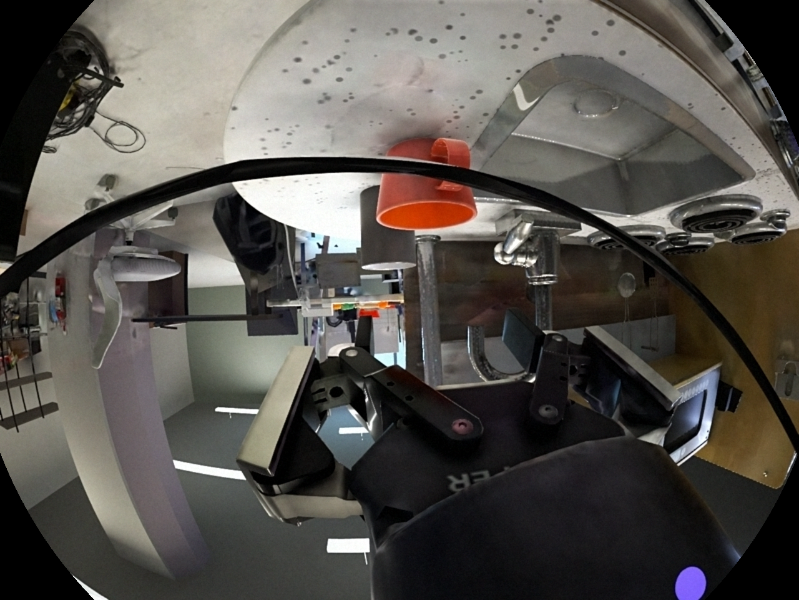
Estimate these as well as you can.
Tell me whether the tap lever is left or right of the end effector. Format: JSON
Answer: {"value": "right"}
Where is the sink at (645, 144) relative to my fingertips, in my own frame? Measure in cm. Format: JSON Count right and up and forward as positive.
Answer: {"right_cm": 24.7, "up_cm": 15.1, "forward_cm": 8.3}
to point at point (473, 348) how must the gripper move in left right and up down
Measure in cm. Format: JSON Positive means right and up.
Answer: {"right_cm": 7.1, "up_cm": -10.0}
Tell me the horizontal and vertical moves to align the end effector with point (529, 216). Measure in cm. Format: JSON Positive means right and up.
Answer: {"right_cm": 10.0, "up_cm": 5.3}
Determine the axial distance between the fingertips and the tap lever. Measure in cm. Format: JSON
Answer: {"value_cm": 9.2}
Tool tip moves 4 centimetres along its heading. Still short of point (529, 216) afterwards? Format: JSON
Answer: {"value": true}
Please estimate the fingertips' distance from point (414, 319). Measure in cm. Format: JSON
Answer: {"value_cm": 25.4}
